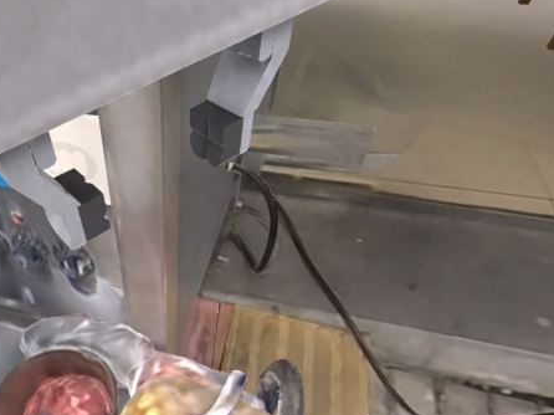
**Question:** Give the 3D distance separating the surface at <21, 292> and the surface at <389, 153>. Report lengths in feet. Leave out the unit.
**Answer:** 4.1

**Question:** Give the 3D distance separating the surface at <406, 119> and the surface at <350, 179>. Report lengths in feet. Leave out the unit.
**Answer:** 1.5

**Question:** Give the 3D distance separating the surface at <123, 363> and the surface at <503, 199>. Report lengths in feet. Leave out the unit.
**Answer:** 4.2

**Question:** how far away is the surface at <389, 153> from the camera in this shot
Report lengths in feet. Leave out the unit.
**Answer:** 5.0

**Question:** How much more depth does the surface at <406, 119> have than the surface at <21, 292> (feet)? Leave out the unit.
**Answer:** 3.9

**Question:** Which is further off, the surface at <123, 363> or the surface at <350, 179>?
**Answer:** surface at <350, 179>

**Question:** Which is the far one, the surface at <503, 199> or the surface at <507, 145>?
**Answer:** surface at <507, 145>

